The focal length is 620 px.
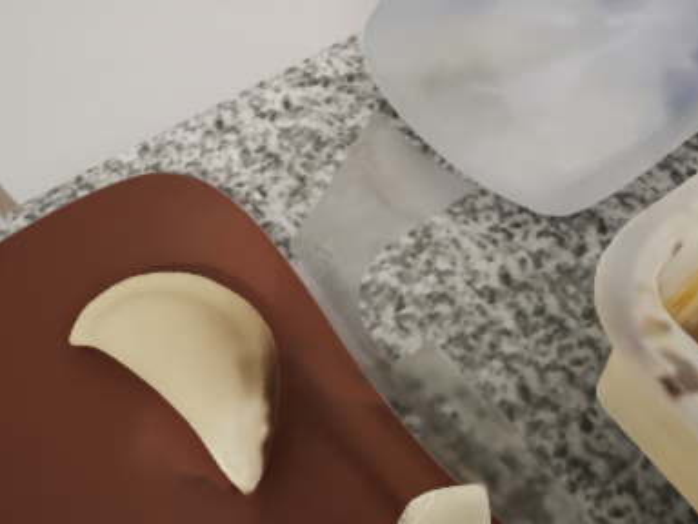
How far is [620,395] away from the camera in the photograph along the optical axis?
20.6cm

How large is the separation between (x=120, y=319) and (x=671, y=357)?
18.0cm

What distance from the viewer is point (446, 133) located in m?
0.284

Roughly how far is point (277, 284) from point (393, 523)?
10.2cm

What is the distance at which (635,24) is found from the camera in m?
0.272

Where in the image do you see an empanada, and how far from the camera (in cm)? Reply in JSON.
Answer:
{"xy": [208, 361], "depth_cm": 21.6}

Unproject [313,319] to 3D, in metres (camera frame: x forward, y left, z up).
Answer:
(0.246, 0.014, -0.023)

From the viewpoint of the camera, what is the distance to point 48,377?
0.790 feet

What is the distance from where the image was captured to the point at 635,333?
0.501 feet

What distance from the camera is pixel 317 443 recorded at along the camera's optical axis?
22.1 cm

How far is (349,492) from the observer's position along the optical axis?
21.2 centimetres

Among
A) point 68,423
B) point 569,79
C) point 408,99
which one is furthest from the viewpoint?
point 408,99

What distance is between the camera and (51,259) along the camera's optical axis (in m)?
0.269

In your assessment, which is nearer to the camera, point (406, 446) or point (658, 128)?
point (406, 446)

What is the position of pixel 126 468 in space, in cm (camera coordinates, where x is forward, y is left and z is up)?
(22.1, 8.0, -7.4)

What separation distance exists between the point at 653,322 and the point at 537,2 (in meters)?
0.194

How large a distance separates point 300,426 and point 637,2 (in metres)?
0.234

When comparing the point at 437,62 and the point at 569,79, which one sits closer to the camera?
the point at 569,79
